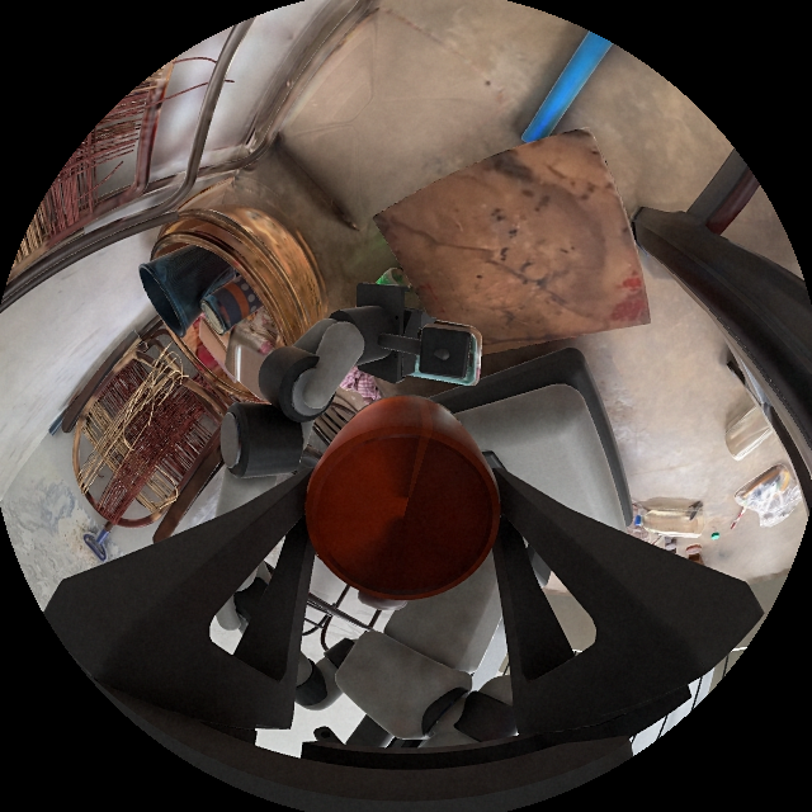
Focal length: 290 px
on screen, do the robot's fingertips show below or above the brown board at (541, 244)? below
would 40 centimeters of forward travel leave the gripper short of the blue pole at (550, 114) nope
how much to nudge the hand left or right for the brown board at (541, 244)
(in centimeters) 17 centimeters to the right
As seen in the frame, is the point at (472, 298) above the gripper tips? yep
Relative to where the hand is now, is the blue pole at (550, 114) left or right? right
